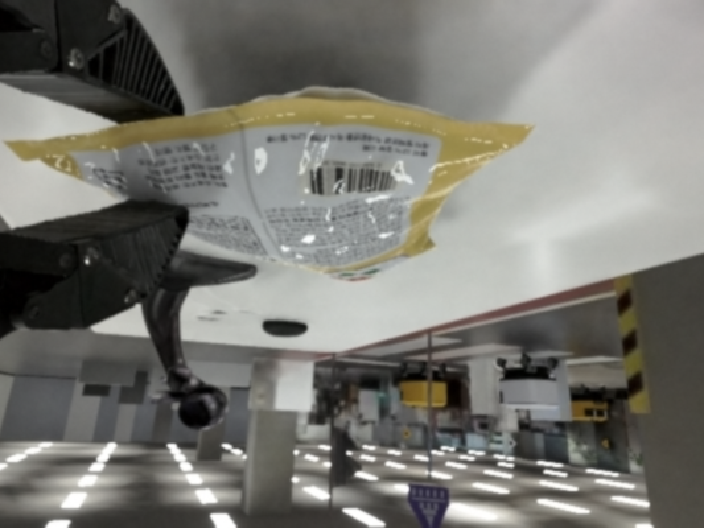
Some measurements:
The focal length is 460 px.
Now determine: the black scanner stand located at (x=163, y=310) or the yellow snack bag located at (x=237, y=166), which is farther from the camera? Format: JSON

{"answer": "black scanner stand"}

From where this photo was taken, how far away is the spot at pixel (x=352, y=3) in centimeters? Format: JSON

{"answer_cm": 17.9}

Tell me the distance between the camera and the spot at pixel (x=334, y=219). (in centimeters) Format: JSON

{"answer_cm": 19.6}

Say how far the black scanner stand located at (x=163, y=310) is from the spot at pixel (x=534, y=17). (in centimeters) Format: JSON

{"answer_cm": 42.9}

